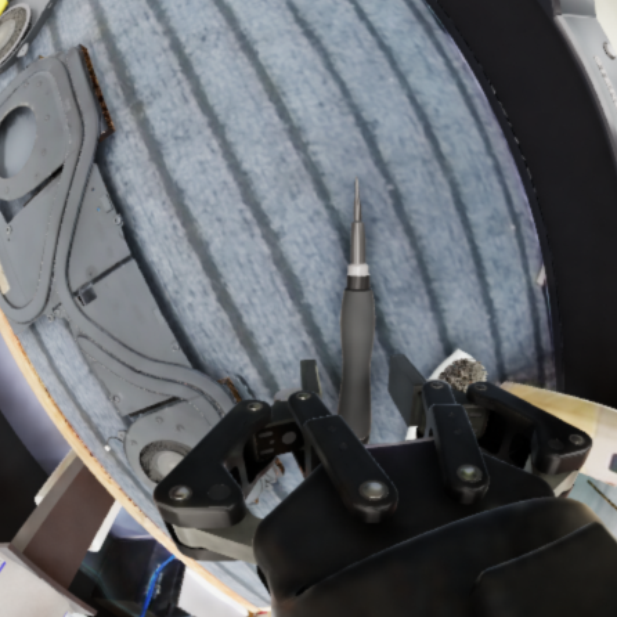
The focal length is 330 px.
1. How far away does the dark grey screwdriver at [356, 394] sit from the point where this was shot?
Approximately 16.9cm.
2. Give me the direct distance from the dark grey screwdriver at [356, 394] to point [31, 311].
Roughly 20.9cm.
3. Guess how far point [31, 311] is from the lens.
It's roughly 15.5cm from the lens.
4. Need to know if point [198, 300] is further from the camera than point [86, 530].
Nope
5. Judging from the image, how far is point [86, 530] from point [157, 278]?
Straight line: 66.6cm.
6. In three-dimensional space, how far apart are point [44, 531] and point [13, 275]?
I get 56.8cm.
